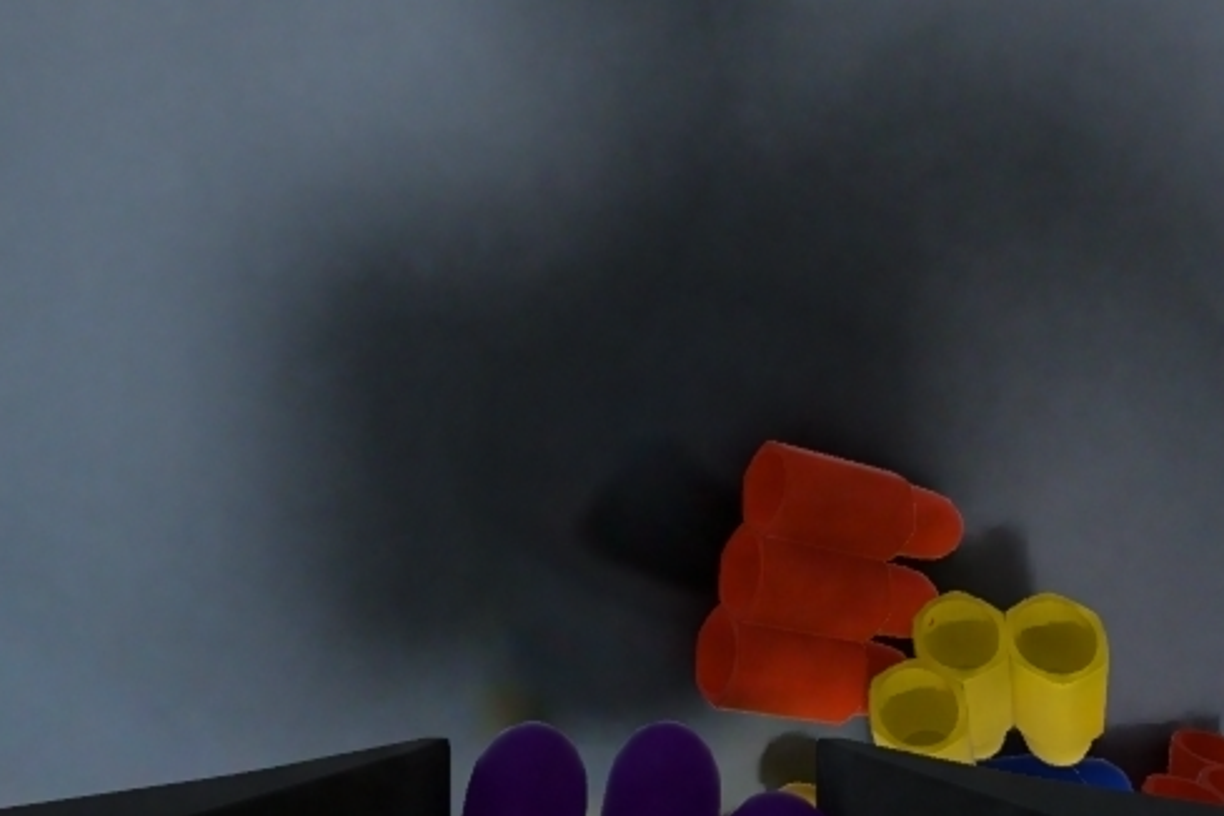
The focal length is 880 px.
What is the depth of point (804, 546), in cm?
14.0
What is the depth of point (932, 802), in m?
0.055
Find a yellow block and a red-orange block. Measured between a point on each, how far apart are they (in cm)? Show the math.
Yellow block: pixel (1004, 682), depth ≈ 14.0 cm
Red-orange block: pixel (769, 629), depth ≈ 14.0 cm
Gap in the image plane ≈ 3.9 cm
Depth gap = 14.0 - 14.0 = 0.0 cm
Distance = sqrt(gap in the image plane^2 + depth gap^2) = sqrt(3.9^2 + 0.0^2) = 3.9 cm
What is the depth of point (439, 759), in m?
0.082
